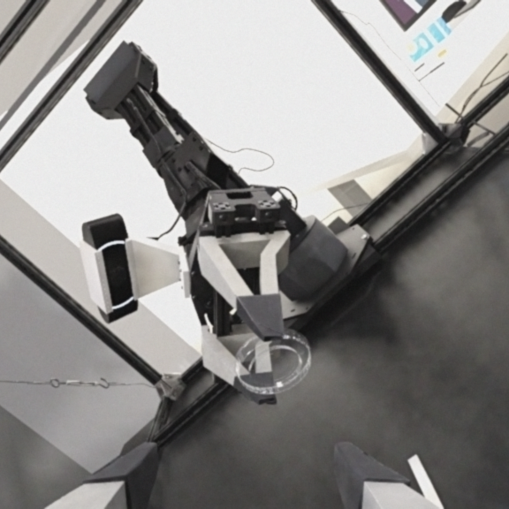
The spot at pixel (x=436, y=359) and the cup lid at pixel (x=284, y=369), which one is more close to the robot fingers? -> I'd say the cup lid at pixel (x=284, y=369).
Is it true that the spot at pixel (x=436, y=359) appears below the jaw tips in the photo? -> No.
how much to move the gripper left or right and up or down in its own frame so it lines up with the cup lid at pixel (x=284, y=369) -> Move 22 millimetres right and 32 millimetres down.
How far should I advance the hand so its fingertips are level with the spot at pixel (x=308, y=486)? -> 198 millimetres ahead.
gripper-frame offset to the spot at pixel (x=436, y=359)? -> It's 176 millimetres right, 103 millimetres down and 230 millimetres forward in the gripper's frame.
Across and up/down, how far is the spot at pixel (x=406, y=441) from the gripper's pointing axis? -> Shift 132 millimetres right and 146 millimetres down.
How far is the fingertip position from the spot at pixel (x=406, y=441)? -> 261 millimetres away.
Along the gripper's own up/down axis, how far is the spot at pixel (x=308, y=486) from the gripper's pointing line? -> Move 221 millimetres down.
